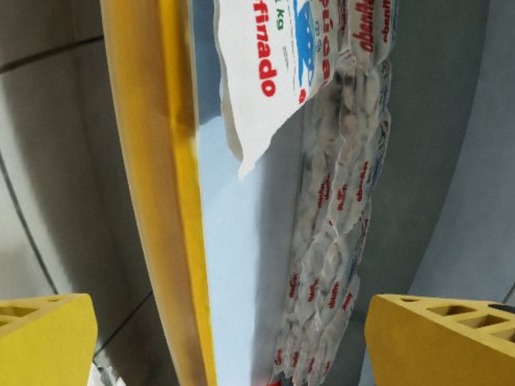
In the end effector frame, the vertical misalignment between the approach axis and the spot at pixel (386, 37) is 13.6 cm up.
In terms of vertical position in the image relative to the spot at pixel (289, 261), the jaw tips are further down.
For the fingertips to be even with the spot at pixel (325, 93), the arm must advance 32.6 cm.
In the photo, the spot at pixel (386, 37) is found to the right of the gripper.
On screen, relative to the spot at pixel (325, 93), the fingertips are lower.
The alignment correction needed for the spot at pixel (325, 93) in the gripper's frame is 11.7 cm right and 7.3 cm up.
